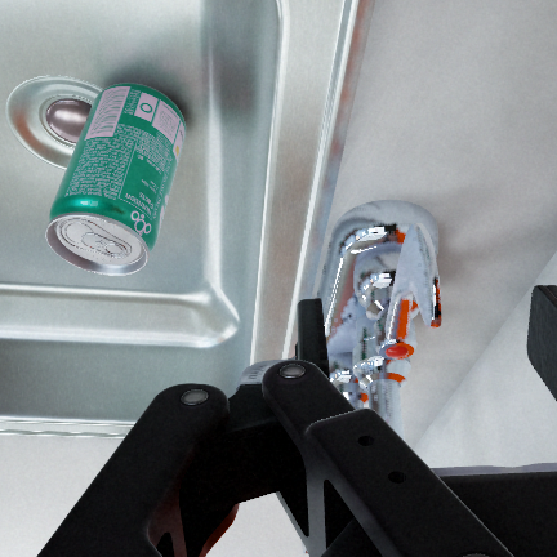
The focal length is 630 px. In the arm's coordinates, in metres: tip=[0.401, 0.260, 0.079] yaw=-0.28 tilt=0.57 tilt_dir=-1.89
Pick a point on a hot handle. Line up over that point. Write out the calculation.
Hot handle: pixel (399, 292)
Where the gripper would land: (388, 57)
Gap right in the image ≈ 0.002 m
Gap up in the image ≈ -0.059 m
Image right, in the arm's axes = (cos(yaw), sin(yaw)) = (cos(-0.28), sin(-0.28)) = (0.961, -0.276)
Image up, in the arm's axes = (-sin(yaw), cos(yaw)) = (0.276, 0.961)
Move = gap right * image right + gap up * image up = 0.002 * (0.961, -0.276) + (-0.059) * (0.276, 0.961) = (-0.014, -0.057) m
New position = tip + move = (0.401, 0.260) + (-0.014, -0.057) = (0.387, 0.203) m
Distance to move = sqrt((-0.014)^2 + (-0.057)^2) = 0.059 m
Lined up before the move (within 0.02 m)? 0.059 >= 0.02, so no
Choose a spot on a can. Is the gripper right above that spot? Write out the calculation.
Can: pixel (127, 208)
Where the gripper would land: (388, 57)
Gap right in the image ≈ -0.126 m
Gap up in the image ≈ -0.096 m
Image right, in the arm's axes = (cos(yaw), sin(yaw)) = (cos(-0.28), sin(-0.28)) = (0.961, -0.276)
Image up, in the arm's axes = (-sin(yaw), cos(yaw)) = (0.276, 0.961)
Move = gap right * image right + gap up * image up = -0.126 * (0.961, -0.276) + (-0.096) * (0.276, 0.961) = (-0.148, -0.057) m
New position = tip + move = (0.401, 0.260) + (-0.148, -0.057) = (0.253, 0.203) m
Distance to move = sqrt((-0.148)^2 + (-0.057)^2) = 0.159 m
Lined up (within 0.02 m)? 0.159 >= 0.02, so no
